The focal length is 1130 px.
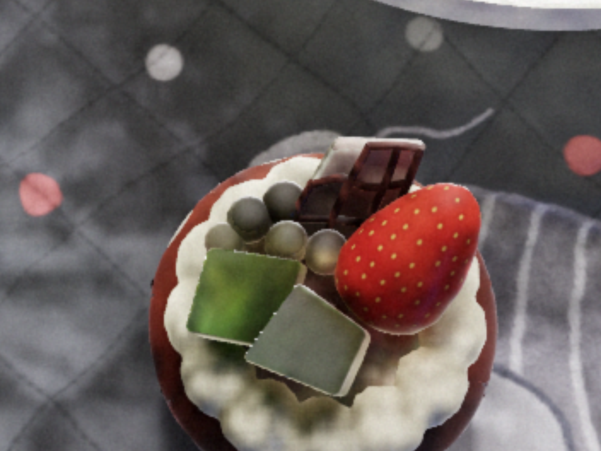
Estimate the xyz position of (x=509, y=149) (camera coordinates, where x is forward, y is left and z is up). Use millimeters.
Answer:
(269, -49, 18)

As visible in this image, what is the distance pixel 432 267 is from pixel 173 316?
4.7 cm

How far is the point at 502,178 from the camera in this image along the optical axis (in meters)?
0.27

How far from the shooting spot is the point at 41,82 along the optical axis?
0.27 metres

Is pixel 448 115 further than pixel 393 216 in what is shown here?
Yes

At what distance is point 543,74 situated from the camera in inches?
10.84

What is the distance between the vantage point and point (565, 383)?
10.12 inches

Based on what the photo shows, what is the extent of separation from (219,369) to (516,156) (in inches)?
4.12

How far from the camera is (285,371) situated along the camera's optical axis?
18.9 cm

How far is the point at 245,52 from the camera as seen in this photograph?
0.27 metres

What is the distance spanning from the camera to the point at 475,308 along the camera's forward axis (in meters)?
0.20

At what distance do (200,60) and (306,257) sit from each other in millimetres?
87

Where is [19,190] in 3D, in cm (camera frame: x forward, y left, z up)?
(26.1, 6.6, 0.8)

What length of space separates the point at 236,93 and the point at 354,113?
28 millimetres

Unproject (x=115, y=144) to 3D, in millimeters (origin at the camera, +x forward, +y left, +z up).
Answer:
(266, 44, 19)

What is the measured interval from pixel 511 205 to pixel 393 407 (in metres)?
0.08

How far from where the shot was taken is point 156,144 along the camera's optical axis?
26.6 centimetres

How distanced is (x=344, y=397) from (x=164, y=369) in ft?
0.12

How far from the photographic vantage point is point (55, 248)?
0.847 ft
